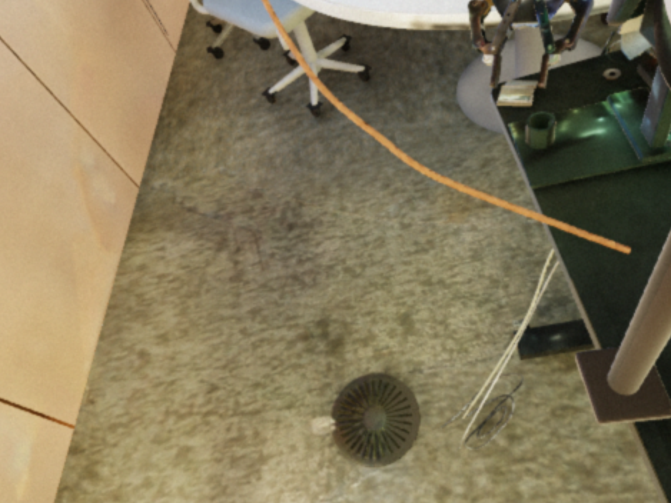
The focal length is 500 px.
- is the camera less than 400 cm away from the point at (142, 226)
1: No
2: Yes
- 2
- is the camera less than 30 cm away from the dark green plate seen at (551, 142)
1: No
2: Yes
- 1
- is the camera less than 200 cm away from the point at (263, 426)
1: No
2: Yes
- 2
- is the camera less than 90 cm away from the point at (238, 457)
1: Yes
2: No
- 2
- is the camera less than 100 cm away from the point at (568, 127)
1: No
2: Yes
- 2
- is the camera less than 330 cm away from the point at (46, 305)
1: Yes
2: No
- 1
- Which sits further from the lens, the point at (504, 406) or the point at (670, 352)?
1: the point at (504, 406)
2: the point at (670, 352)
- 1
